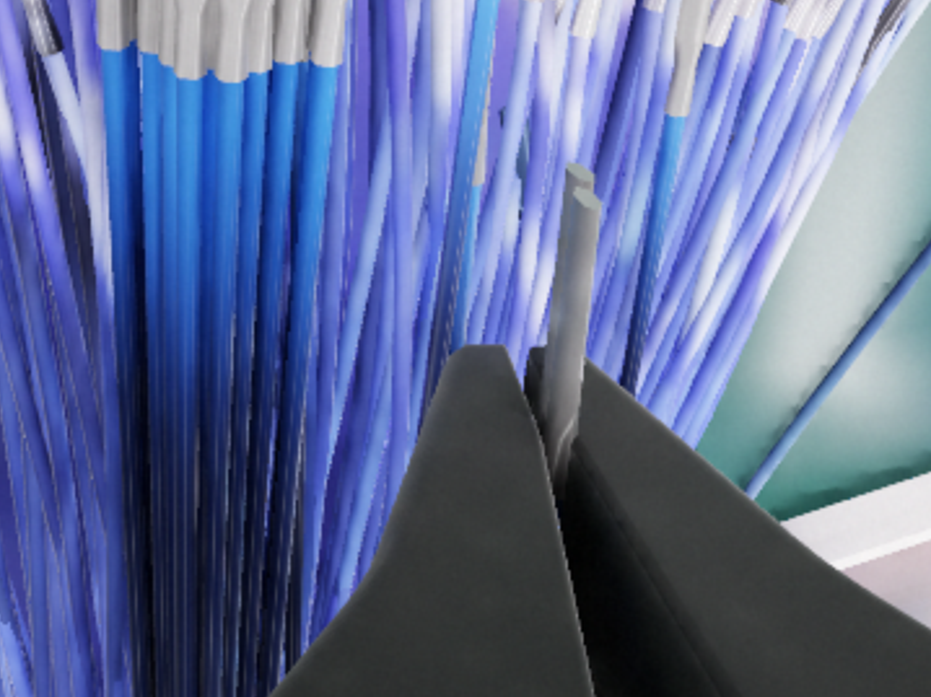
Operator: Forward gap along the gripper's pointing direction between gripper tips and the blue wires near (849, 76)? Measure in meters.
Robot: 0.042 meters
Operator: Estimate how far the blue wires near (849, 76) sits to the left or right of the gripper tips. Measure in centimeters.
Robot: right 3.2 centimeters
